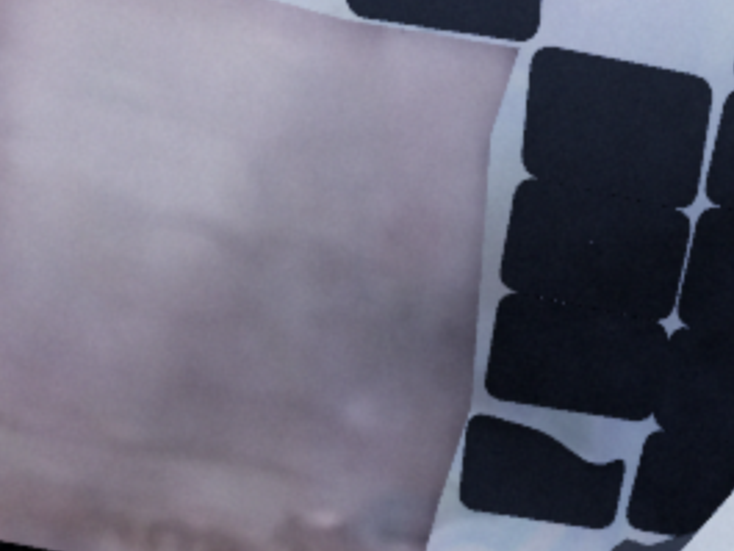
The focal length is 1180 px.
How far is the white sheet located at (x=657, y=488) from the point at (x=339, y=200)?
1. 2.0 cm
2. 5.9 cm
3. 3.4 cm
4. 10.1 cm
Answer:
4
Quick one: depth of the point at (x=328, y=228)?
1. 26.9 cm
2. 52.7 cm
Answer:
1
From the point at (x=419, y=402), how far is the point at (x=560, y=217)?
1. 5.5 cm
2. 12.0 cm
Answer:
1
Compute the depth of the white sheet located at (x=657, y=488) in camera coordinates.
1. 27.5 cm
2. 19.6 cm
Answer:
1
What distance separates the point at (x=682, y=73) from the camera?
1. 25.3 cm
2. 54.1 cm
3. 116.0 cm
4. 248.3 cm
Answer:
1
How far away does the point at (x=131, y=261) sit from the point where this was shot?
1. 13.5 cm
2. 27.3 cm
Answer:
2
Is the point at (x=560, y=217) less than 14 cm out from the lens?
1. Yes
2. No
Answer:
2
Where along the depth axis is the point at (x=308, y=20), counting from the camera?
1. 106.3 cm
2. 52.4 cm
3. 215.6 cm
4. 25.8 cm
Answer:
4
